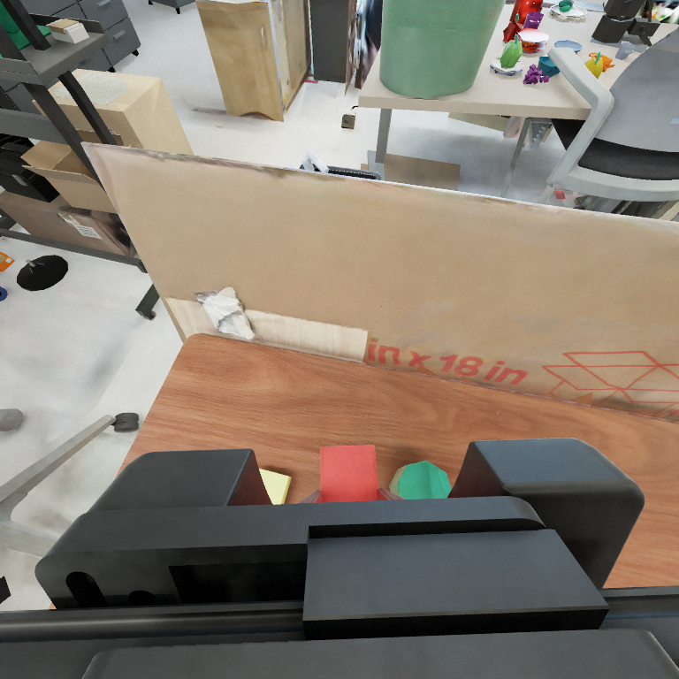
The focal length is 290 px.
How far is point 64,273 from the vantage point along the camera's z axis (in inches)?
51.33

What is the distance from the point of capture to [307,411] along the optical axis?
0.277 metres

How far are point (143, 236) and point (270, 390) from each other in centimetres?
17.9

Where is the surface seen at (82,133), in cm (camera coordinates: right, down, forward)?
(-95.9, -76.8, 109.5)

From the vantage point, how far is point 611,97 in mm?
792

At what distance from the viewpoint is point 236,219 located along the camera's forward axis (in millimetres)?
228

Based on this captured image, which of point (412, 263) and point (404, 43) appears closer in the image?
point (412, 263)

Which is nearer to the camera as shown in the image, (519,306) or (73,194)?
(519,306)

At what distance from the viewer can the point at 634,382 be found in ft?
0.883

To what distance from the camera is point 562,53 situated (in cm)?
89.9

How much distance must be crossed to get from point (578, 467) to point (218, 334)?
34.7cm

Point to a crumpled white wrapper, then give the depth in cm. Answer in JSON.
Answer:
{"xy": [226, 311], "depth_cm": 29.9}

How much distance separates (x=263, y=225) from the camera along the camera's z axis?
22.7 cm

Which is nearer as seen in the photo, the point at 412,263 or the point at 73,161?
the point at 412,263

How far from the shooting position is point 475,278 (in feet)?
0.732

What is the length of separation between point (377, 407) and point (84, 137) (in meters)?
1.531

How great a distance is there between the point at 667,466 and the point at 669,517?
0.139ft

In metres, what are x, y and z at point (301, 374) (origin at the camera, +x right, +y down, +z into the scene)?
(-0.039, 0.035, 0.294)
